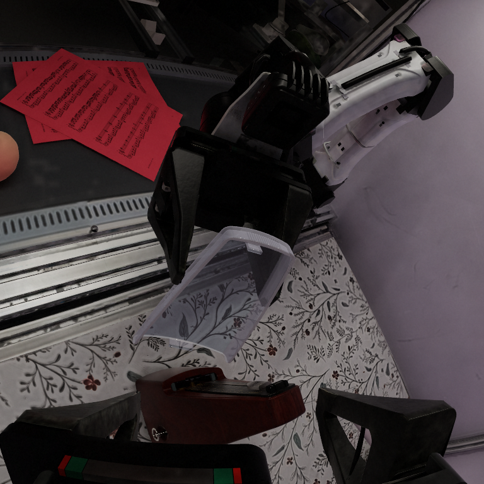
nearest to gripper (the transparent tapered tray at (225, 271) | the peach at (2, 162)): The transparent tapered tray.
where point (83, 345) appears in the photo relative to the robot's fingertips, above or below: Above.
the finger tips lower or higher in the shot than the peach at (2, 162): Lower.
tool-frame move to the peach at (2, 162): 27 centimetres to the left, then 16 centimetres up, then 21 centimetres forward.
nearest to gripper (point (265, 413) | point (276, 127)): Point (265, 413).
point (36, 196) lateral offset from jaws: 24 centimetres to the left.
